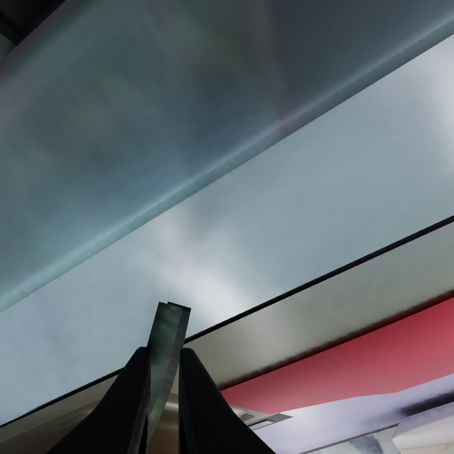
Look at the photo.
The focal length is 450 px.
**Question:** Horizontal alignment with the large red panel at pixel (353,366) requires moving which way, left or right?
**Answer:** right

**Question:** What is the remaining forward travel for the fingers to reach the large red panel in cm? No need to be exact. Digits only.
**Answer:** 12

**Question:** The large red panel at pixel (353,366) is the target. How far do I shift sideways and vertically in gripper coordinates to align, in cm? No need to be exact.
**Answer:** 11 right and 11 down

